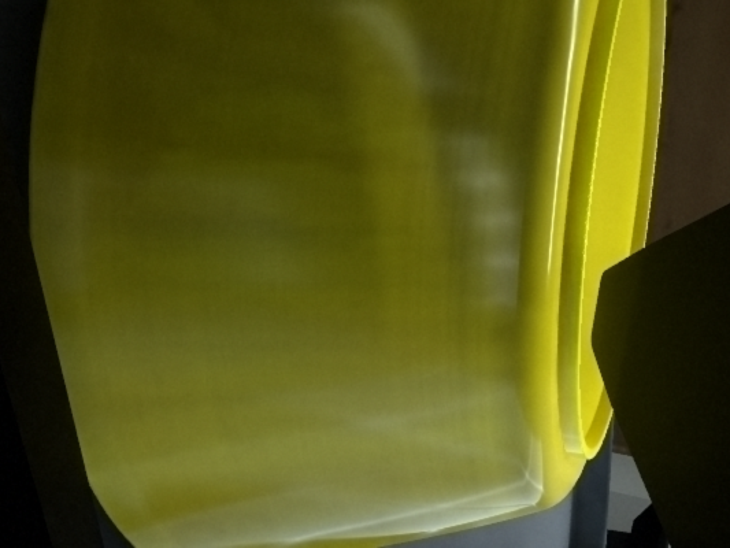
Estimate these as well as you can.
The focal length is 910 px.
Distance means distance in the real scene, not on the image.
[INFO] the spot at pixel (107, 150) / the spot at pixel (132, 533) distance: 6.5 cm
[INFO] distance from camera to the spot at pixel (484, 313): 12.5 cm
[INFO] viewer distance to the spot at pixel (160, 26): 11.9 cm
